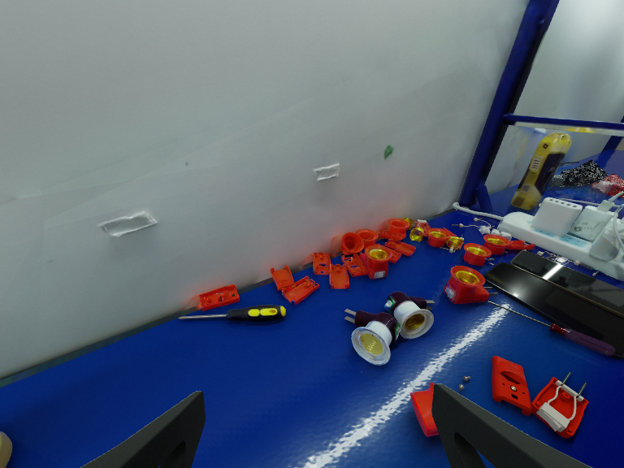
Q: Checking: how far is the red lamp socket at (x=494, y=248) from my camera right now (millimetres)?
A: 462 millimeters from the camera.
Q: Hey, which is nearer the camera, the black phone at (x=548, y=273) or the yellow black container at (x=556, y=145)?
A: The black phone, it seems.
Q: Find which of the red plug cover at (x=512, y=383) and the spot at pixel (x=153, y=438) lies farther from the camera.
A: The red plug cover at (x=512, y=383) sits farther back.
